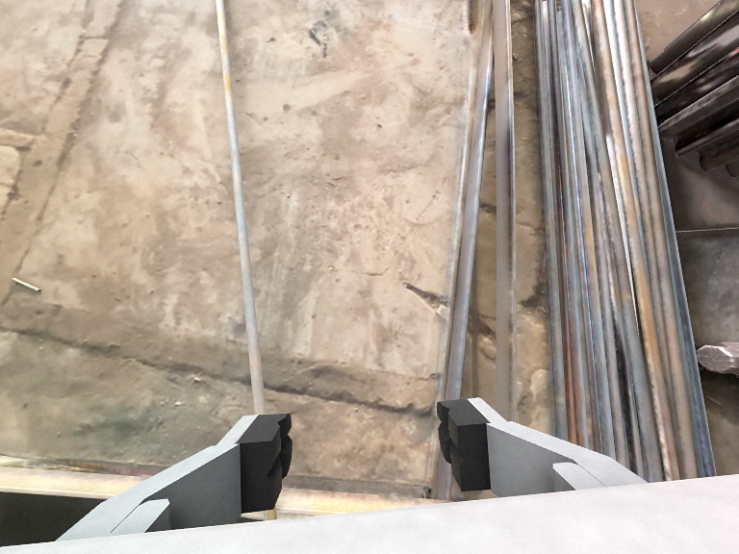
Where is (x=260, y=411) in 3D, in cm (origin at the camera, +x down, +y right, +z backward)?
(14.1, -11.5, -24.2)

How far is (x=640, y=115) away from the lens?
31.9cm

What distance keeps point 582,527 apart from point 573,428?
384 millimetres

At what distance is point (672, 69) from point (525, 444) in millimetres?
581

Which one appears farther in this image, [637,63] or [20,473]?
[637,63]

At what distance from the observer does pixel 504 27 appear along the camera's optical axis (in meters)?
0.30

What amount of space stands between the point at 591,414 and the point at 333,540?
0.41m

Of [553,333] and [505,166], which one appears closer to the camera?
[505,166]

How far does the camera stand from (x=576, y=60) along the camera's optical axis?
35.2cm

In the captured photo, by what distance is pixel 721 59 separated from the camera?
292mm

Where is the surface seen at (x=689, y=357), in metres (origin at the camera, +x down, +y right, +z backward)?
(0.104, 0.413, -0.297)

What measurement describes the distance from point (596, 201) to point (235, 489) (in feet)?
1.52

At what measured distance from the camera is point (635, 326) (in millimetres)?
283

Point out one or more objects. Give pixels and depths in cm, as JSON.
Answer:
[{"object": "long grey rod", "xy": [225, 62], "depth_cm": 34.0}, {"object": "steel rod", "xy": [580, 431], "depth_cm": 28.7}]

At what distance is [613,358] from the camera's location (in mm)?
294

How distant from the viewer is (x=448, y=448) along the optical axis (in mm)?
73

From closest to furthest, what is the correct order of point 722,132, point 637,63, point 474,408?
point 474,408 < point 722,132 < point 637,63

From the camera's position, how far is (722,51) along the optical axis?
291 millimetres
